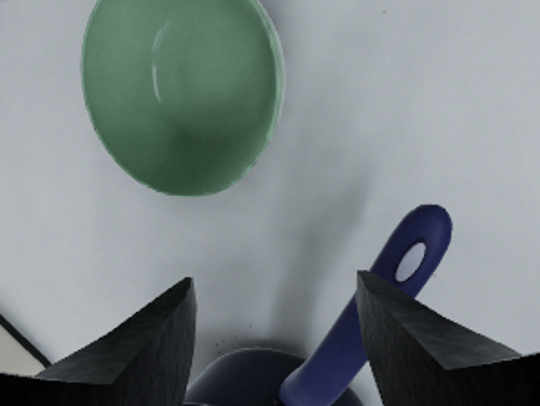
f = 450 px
Input: Let me know whether the surface at (441, 185) is farther from the camera than 4 inches.
Output: Yep.
Input: Nearer to camera: the surface at (361, 267), or the surface at (537, 267)?
Output: The surface at (537, 267).
Input: Check if the surface at (488, 75) is closer to camera than the green bowl @ (163, 33).
Output: Yep.
